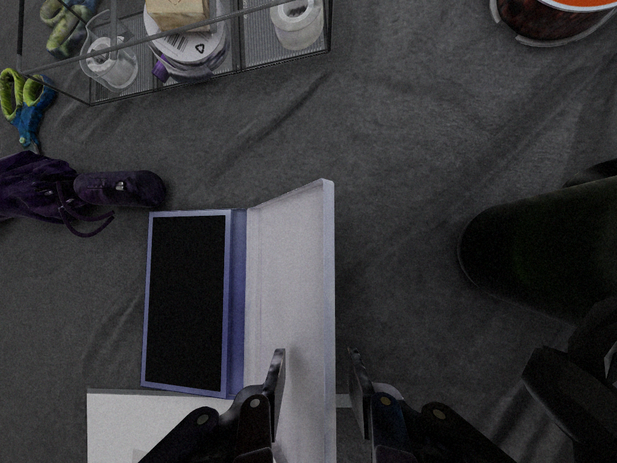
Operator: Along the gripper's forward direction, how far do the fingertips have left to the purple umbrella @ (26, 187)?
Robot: Around 0.056 m to go.
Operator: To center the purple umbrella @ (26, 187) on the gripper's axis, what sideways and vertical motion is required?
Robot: Go 0.288 m left and 0.134 m up.
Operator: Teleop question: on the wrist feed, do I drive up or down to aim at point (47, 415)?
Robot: Shift down.
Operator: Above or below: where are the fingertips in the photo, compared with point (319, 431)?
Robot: In the photo, the fingertips are above point (319, 431).
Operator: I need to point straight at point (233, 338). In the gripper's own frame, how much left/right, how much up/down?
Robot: Move 0.085 m left and 0.024 m down.
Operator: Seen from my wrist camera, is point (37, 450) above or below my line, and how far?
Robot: Roughly 0.182 m down.
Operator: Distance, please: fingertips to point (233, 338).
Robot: I estimate 0.115 m.
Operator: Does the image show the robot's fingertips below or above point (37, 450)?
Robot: In the image, the robot's fingertips are above point (37, 450).
